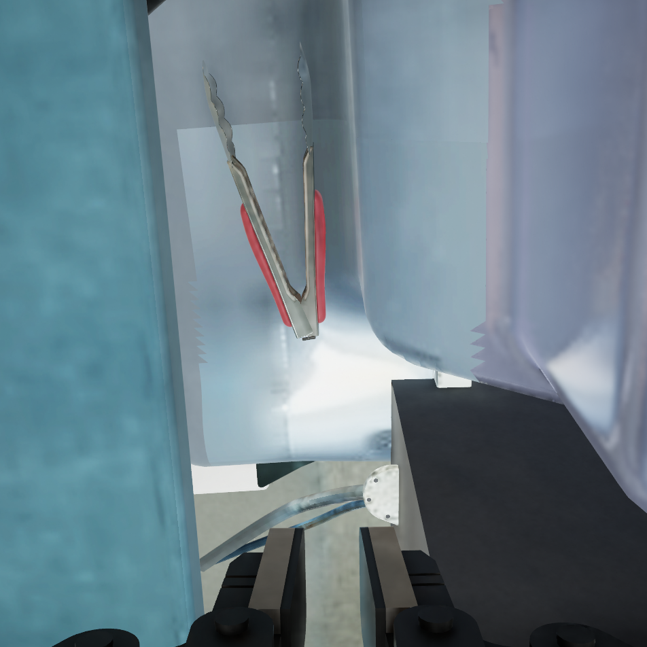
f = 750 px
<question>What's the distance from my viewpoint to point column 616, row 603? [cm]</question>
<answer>About 37.2 cm.</answer>
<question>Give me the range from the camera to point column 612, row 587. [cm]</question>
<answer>About 38.2 cm.</answer>
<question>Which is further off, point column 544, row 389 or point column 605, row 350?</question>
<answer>Point column 544, row 389.</answer>
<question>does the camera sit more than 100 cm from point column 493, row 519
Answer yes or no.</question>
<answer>No.</answer>
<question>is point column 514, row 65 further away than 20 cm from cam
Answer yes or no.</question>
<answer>Yes.</answer>
